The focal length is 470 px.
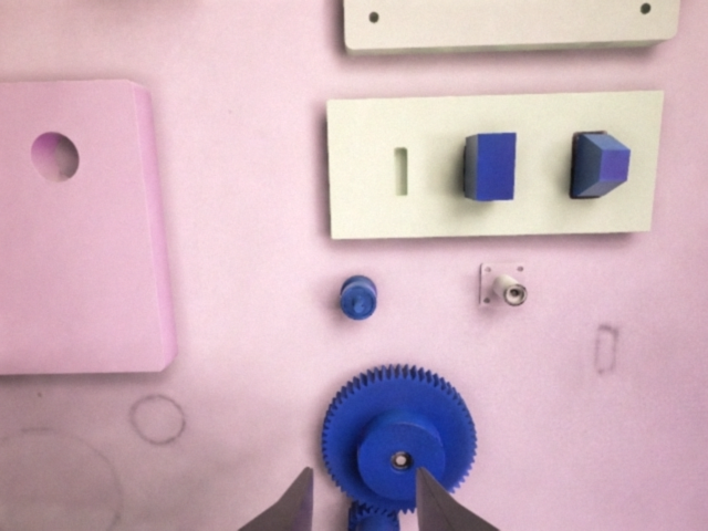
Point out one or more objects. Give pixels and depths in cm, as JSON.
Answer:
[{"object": "large blue gear", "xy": [430, 420], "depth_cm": 18.7}, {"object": "blue block", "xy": [499, 184], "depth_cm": 15.2}]

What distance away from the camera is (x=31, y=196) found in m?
0.17

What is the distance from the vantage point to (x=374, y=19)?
163mm

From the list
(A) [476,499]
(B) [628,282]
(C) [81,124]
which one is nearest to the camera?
(C) [81,124]

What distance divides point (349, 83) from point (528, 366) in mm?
131

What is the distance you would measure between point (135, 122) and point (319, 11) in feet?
0.24

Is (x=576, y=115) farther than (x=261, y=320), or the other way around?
(x=261, y=320)

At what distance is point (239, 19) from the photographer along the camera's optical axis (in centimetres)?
16.8

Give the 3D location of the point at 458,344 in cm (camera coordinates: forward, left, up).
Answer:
(19.1, -4.2, -3.2)

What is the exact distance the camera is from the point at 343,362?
194 millimetres

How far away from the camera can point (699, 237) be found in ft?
0.59

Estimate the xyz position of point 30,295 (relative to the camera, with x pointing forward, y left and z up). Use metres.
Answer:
(0.175, 0.120, -0.011)

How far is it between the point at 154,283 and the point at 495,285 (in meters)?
0.13

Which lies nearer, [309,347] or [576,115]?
[576,115]

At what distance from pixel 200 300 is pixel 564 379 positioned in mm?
151

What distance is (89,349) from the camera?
0.18m

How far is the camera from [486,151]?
0.15m

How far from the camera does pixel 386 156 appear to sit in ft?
0.55
